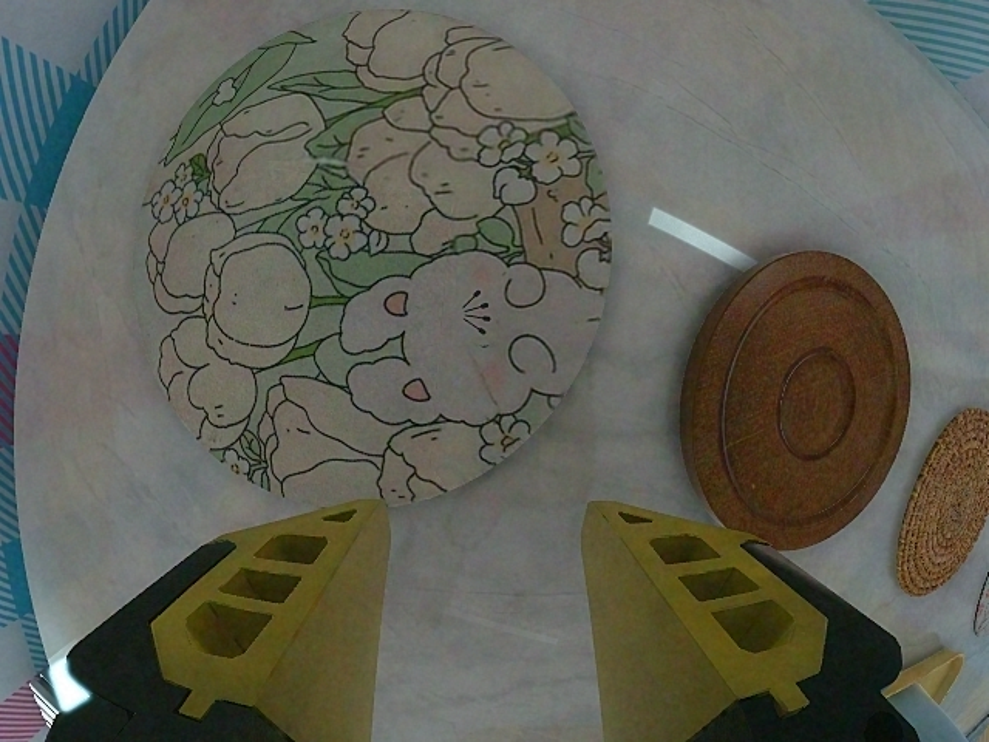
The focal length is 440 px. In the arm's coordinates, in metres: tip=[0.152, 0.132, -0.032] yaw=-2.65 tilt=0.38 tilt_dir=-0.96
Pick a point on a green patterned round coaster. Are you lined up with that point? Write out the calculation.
Green patterned round coaster: at (393, 248)
Going straight down, the gripper lands at: (489, 464)
Error right in the image ≈ -0.030 m
Error up in the image ≈ 0.066 m
Image right, in the arm's axes = (cos(yaw), sin(yaw)) = (cos(-2.65), sin(-2.65)) = (-0.882, -0.472)
Image up, in the arm's axes = (-sin(yaw), cos(yaw)) = (0.472, -0.882)
Move = error right × image right + error up × image up = -0.030 × (-0.882, -0.472) + 0.066 × (0.472, -0.882) = (0.058, -0.044) m
Goal = tip + move = (0.152, 0.132) + (0.058, -0.044) = (0.210, 0.088) m
Length of the move = √(0.058² + (-0.044)²) = 0.073 m
Lined up (within 0.02 m)? 0.073 ≥ 0.02, so no
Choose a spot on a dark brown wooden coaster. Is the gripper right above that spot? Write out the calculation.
Dark brown wooden coaster: at (829, 411)
Going straight down, the gripper lands at: (489, 464)
Error right in the image ≈ 0.123 m
Error up in the image ≈ 0.016 m
Image right, in the arm's axes = (cos(yaw), sin(yaw)) = (cos(-2.65), sin(-2.65)) = (-0.882, -0.472)
Image up, in the arm's axes = (-sin(yaw), cos(yaw)) = (0.472, -0.882)
Move = error right × image right + error up × image up = 0.123 × (-0.882, -0.472) + 0.016 × (0.472, -0.882) = (-0.101, -0.072) m
Goal = tip + move = (0.152, 0.132) + (-0.101, -0.072) = (0.051, 0.060) m
Length of the move = √((-0.101)² + (-0.072)²) = 0.124 m
Lined up (within 0.02 m)? 0.124 ≥ 0.02, so no
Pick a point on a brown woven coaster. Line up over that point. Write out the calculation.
Brown woven coaster: at (934, 529)
Going straight down, the gripper lands at: (489, 464)
Error right in the image ≈ 0.227 m
Error up in the image ≈ -0.049 m
Image right, in the arm's axes = (cos(yaw), sin(yaw)) = (cos(-2.65), sin(-2.65)) = (-0.882, -0.472)
Image up, in the arm's axes = (-sin(yaw), cos(yaw)) = (0.472, -0.882)
Move = error right × image right + error up × image up = 0.227 × (-0.882, -0.472) + (-0.049) × (0.472, -0.882) = (-0.223, -0.064) m
Goal = tip + move = (0.152, 0.132) + (-0.223, -0.064) = (-0.071, 0.068) m
Length of the move = √((-0.223)² + (-0.064)²) = 0.232 m
Lined up before the move (within 0.02 m)? 0.232 ≥ 0.02, so no
